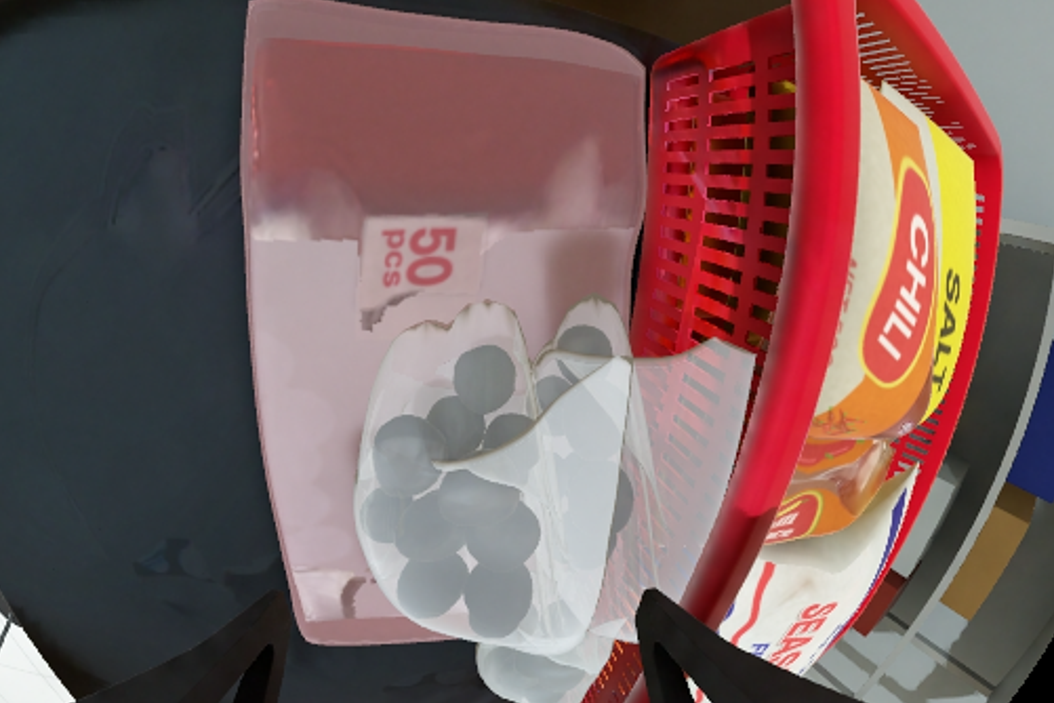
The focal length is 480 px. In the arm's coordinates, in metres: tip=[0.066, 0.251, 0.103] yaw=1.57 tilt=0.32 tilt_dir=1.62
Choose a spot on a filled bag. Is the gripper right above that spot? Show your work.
Filled bag: at (438, 459)
Going straight down, the gripper lands at: (436, 555)
Error right in the picture ~ 0.003 m
Error up in the picture ~ 0.033 m
Picture right, in the arm's axes = (cos(yaw), sin(yaw)) = (cos(1.57), sin(1.57)) = (0.001, 1.000)
Picture up, in the arm's axes = (-sin(yaw), cos(yaw)) = (-1.000, 0.001)
Move = error right * picture right + error up * picture up = 0.003 * (0.001, 1.000) + 0.033 * (-1.000, 0.001) = (-0.033, 0.003) m
Target = tip + move = (0.066, 0.251) + (-0.033, 0.003) = (0.033, 0.254) m
Distance to move = sqrt((-0.033)**2 + 0.003**2) = 0.033 m
Lined up (within 0.02 m)? 0.033 >= 0.02, so no
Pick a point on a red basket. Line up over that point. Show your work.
Red basket: at (823, 68)
Going straight down, the gripper lands at: (436, 555)
Error right in the picture ~ 0.082 m
Error up in the picture ~ 0.137 m
Picture right, in the arm's axes = (cos(yaw), sin(yaw)) = (cos(1.57), sin(1.57)) = (0.001, 1.000)
Picture up, in the arm's axes = (-sin(yaw), cos(yaw)) = (-1.000, 0.001)
Move = error right * picture right + error up * picture up = 0.082 * (0.001, 1.000) + 0.137 * (-1.000, 0.001) = (-0.137, 0.082) m
Target = tip + move = (0.066, 0.251) + (-0.137, 0.082) = (-0.071, 0.333) m
Distance to move = sqrt((-0.137)**2 + 0.082**2) = 0.160 m
Lined up before the move (within 0.02 m)? 0.160 >= 0.02, so no
